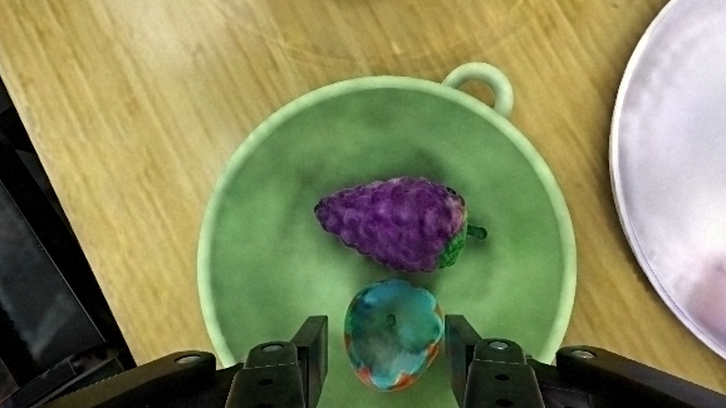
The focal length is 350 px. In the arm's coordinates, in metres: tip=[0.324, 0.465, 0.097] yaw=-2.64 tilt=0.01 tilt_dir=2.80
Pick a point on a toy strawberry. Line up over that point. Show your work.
Toy strawberry: at (378, 332)
Spot straight below the gripper: (386, 333)
Offset right in the picture ≈ -0.003 m
Offset up in the picture ≈ 0.001 m
Picture right, in the arm's axes = (cos(yaw), sin(yaw)) = (cos(-2.64), sin(-2.64)) = (-0.877, -0.481)
Picture up, in the arm's axes = (-sin(yaw), cos(yaw)) = (0.481, -0.877)
Move = offset right × picture right + offset up × picture up = -0.003 × (-0.877, -0.481) + 0.001 × (0.481, -0.877) = (0.003, 0.001) m
New position = tip + move = (0.324, 0.465) + (0.003, 0.001) = (0.327, 0.466) m
Length of the move = √(0.003² + 0.001²) = 0.003 m
Lined up before moving (within 0.02 m)? 0.003 < 0.02, so yes
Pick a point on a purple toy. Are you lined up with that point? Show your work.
Purple toy: at (398, 216)
Spot straight below the gripper: (386, 333)
Offset right in the picture ≈ 0.005 m
Offset up in the picture ≈ 0.047 m
Picture right, in the arm's axes = (cos(yaw), sin(yaw)) = (cos(-2.64), sin(-2.64)) = (-0.877, -0.481)
Picture up, in the arm's axes = (-sin(yaw), cos(yaw)) = (0.481, -0.877)
Move = offset right × picture right + offset up × picture up = 0.005 × (-0.877, -0.481) + 0.047 × (0.481, -0.877) = (0.018, -0.044) m
New position = tip + move = (0.324, 0.465) + (0.018, -0.044) = (0.342, 0.421) m
Length of the move = √(0.018² + (-0.044)²) = 0.048 m
Lined up (within 0.02 m)? 0.048 ≥ 0.02, so no
